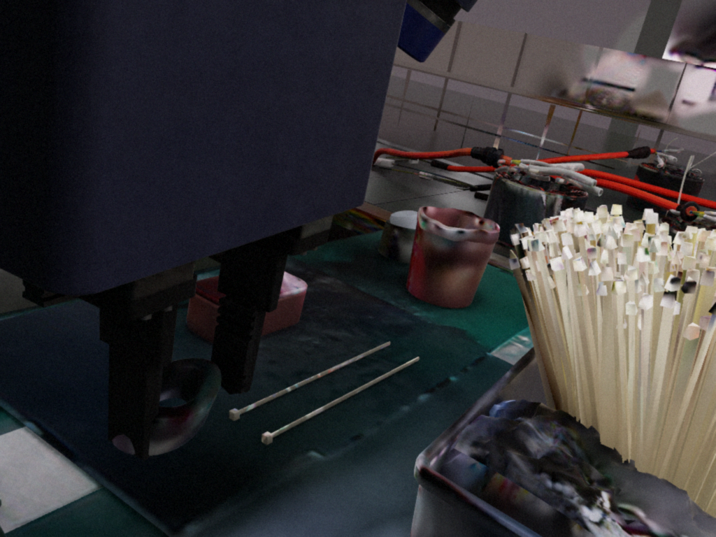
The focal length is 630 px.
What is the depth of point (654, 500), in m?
0.252
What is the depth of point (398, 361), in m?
0.450
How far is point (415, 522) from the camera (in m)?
0.257
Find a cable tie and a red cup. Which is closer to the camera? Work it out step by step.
Cable tie: at (269, 438), depth ≈ 33.5 cm
Red cup: at (444, 233), depth ≈ 52.1 cm
Depths: 33.5 < 52.1
Closer to the camera: cable tie
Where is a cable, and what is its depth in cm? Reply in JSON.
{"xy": [645, 152], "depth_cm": 114.3}
